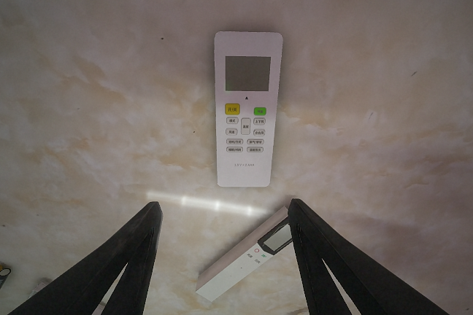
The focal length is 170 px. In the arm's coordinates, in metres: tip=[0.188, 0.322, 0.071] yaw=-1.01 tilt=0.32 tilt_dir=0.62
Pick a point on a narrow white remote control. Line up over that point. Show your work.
Narrow white remote control: at (210, 278)
Going straight down, the gripper lands at: (227, 168)
Error right in the image: about -0.022 m
Error up in the image: about -0.147 m
Image right, in the arm's axes = (cos(yaw), sin(yaw)) = (cos(-1.01), sin(-1.01)) = (0.532, -0.847)
Image up, in the arm's axes = (-sin(yaw), cos(yaw)) = (0.847, 0.532)
Move = error right * image right + error up * image up = -0.022 * (0.532, -0.847) + (-0.147) * (0.847, 0.532) = (-0.136, -0.060) m
Goal = tip + move = (0.188, 0.322) + (-0.136, -0.060) = (0.052, 0.262) m
Distance to move = sqrt((-0.136)^2 + (-0.060)^2) = 0.149 m
Lined up to begin with (within 0.02 m)? 0.149 >= 0.02, so no
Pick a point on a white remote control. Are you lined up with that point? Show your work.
White remote control: at (240, 76)
Going straight down, the gripper lands at: (227, 168)
Error right in the image: about 0.011 m
Error up in the image: about 0.080 m
Image right, in the arm's axes = (cos(yaw), sin(yaw)) = (cos(-1.01), sin(-1.01)) = (0.532, -0.847)
Image up, in the arm's axes = (-sin(yaw), cos(yaw)) = (0.847, 0.532)
Move = error right * image right + error up * image up = 0.011 * (0.532, -0.847) + 0.080 * (0.847, 0.532) = (0.074, 0.033) m
Goal = tip + move = (0.188, 0.322) + (0.074, 0.033) = (0.262, 0.355) m
Distance to move = sqrt(0.074^2 + 0.033^2) = 0.081 m
Lined up (within 0.02 m)? 0.081 >= 0.02, so no
